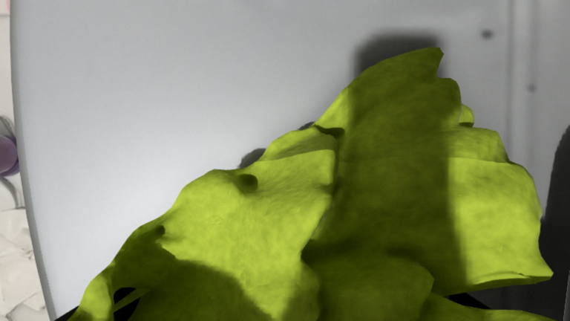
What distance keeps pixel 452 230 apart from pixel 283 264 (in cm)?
3.9

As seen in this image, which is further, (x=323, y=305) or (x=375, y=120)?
(x=375, y=120)

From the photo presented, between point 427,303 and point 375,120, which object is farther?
point 375,120

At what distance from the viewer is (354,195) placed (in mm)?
82

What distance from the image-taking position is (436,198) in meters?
0.075

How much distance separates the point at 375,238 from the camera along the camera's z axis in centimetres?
8.4

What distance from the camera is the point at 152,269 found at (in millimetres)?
98

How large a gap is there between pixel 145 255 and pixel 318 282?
52 millimetres

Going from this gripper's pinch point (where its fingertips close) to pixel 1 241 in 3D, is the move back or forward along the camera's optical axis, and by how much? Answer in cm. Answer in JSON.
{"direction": "forward", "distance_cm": 69.1}

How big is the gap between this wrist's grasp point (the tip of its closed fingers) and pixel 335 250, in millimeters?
31

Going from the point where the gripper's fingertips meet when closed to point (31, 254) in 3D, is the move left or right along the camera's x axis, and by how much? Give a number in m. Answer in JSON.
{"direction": "left", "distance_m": 0.611}

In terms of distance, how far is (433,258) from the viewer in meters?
0.079

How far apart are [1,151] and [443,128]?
1005 mm

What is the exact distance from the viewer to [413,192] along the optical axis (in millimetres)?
76

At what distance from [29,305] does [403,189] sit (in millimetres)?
1046

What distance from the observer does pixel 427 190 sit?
0.076 meters

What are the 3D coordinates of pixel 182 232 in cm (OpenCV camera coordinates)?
(-2.9, 2.0, 9.5)

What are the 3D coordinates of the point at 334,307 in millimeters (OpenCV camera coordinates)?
(10, 31, 70)

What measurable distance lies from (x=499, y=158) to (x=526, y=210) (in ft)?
0.042

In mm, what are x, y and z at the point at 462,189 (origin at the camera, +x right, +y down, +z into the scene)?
(39, 6, 74)

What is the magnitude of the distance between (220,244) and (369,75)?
6.9 cm

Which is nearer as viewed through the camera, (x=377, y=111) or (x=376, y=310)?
(x=376, y=310)

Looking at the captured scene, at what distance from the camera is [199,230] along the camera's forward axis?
0.303ft

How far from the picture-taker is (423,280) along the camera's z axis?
71 millimetres

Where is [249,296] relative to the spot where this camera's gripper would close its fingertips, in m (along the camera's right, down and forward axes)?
(-0.007, -0.010, -0.031)
